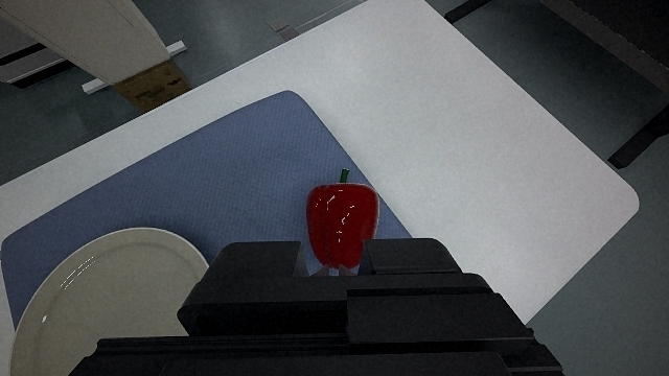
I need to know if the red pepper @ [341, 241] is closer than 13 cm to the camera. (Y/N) N.
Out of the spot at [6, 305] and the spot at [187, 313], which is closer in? The spot at [187, 313] is the nearer one.
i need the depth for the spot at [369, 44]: 38.7 cm from the camera.
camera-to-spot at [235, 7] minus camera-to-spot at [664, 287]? 47.3 cm farther.
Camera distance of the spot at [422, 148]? Around 32.7 cm.
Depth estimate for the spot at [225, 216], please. Somewhere near 24.9 cm.
